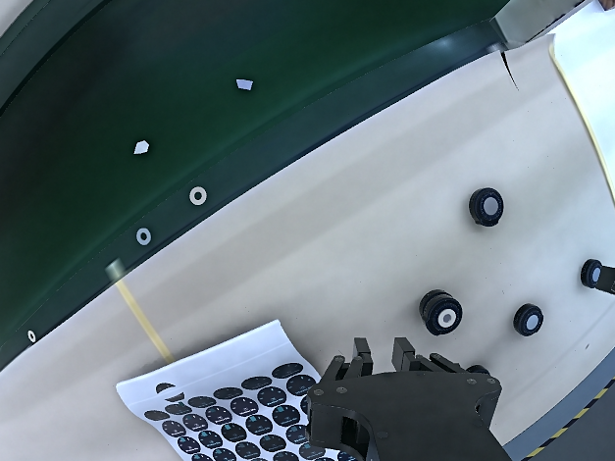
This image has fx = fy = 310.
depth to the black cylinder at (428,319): 211 mm
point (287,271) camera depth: 237 mm
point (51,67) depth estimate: 239 mm
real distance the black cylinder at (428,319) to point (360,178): 116 mm
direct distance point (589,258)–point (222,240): 355 mm
